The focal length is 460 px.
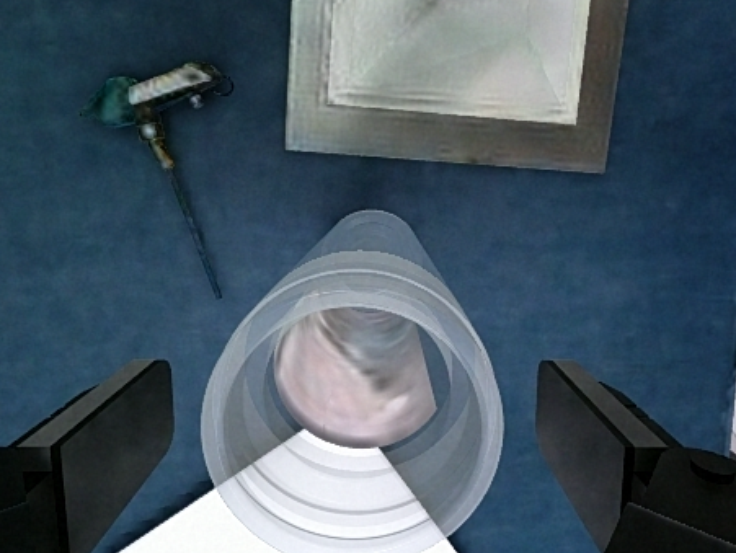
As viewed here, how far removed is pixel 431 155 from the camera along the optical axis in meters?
0.270

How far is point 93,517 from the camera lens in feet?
0.273

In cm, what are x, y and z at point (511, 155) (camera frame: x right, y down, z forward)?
(8.7, -7.3, 27.0)

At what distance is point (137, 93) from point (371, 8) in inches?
5.45

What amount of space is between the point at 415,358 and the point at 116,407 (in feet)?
0.357

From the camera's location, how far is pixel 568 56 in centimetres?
25.4

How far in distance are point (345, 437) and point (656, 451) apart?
87mm

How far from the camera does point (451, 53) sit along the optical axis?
24.2 cm

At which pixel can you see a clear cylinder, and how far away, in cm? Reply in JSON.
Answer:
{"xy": [239, 429], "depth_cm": 10.7}

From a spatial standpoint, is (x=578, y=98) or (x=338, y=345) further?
(x=578, y=98)

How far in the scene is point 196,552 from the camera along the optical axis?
31.6cm

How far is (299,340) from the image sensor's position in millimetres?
167

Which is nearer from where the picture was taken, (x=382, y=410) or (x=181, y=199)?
(x=382, y=410)

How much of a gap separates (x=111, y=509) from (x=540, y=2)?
277 millimetres

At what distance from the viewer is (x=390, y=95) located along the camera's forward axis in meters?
0.260

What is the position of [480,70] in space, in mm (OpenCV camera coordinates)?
(63, -116, 248)

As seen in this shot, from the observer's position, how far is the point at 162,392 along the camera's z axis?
10.7cm

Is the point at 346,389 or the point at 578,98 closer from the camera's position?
the point at 346,389
